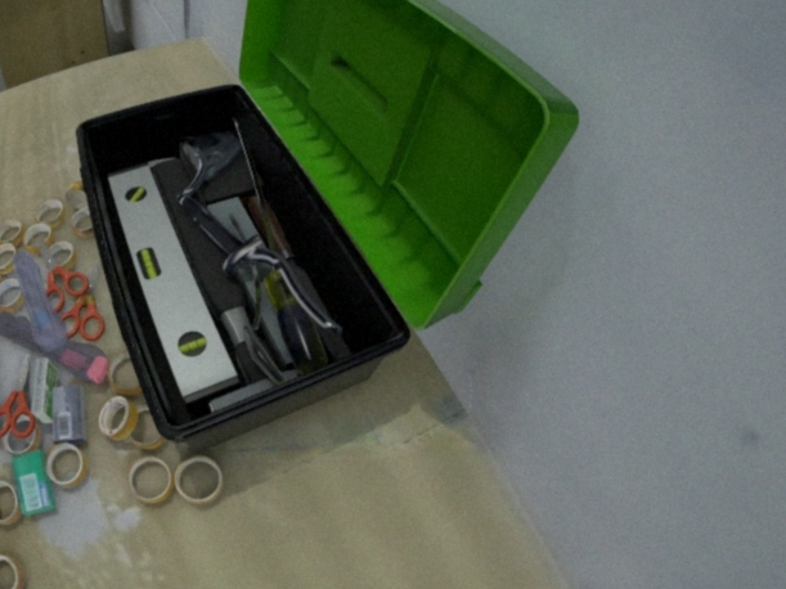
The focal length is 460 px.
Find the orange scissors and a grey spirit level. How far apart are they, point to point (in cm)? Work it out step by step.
Orange scissors: at (86, 302), depth ≈ 41.2 cm
Grey spirit level: at (184, 333), depth ≈ 38.9 cm
Offset across the image ≈ 11.5 cm
Depth offset = 41.2 − 38.9 = 2.3 cm
Straight-line distance = √(offset across the image² + depth offset²) = √(11.5² + 2.3²) = 11.7 cm
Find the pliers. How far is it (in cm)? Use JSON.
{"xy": [239, 253], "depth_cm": 40.3}
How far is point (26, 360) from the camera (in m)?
0.38
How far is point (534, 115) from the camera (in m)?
0.22
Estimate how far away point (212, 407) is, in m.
0.36
